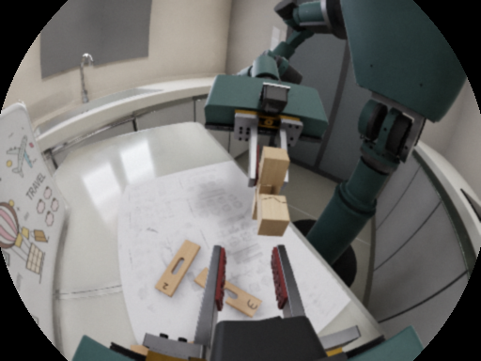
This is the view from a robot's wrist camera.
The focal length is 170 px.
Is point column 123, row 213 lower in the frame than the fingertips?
no
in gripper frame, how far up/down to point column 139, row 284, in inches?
4.7 in down
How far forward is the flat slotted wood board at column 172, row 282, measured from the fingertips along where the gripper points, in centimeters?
4.0 cm
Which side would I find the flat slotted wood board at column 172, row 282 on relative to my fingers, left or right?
left
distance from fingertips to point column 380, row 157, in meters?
0.395 m
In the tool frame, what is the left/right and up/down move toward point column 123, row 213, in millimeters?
234 mm to the left / 79 mm down
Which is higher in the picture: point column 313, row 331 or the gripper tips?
the gripper tips
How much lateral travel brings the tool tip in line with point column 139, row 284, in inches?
5.9 in to the left
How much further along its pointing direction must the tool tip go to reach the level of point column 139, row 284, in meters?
0.030 m
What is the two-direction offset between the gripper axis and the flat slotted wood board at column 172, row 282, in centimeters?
9.8 cm to the left / 11.2 cm down
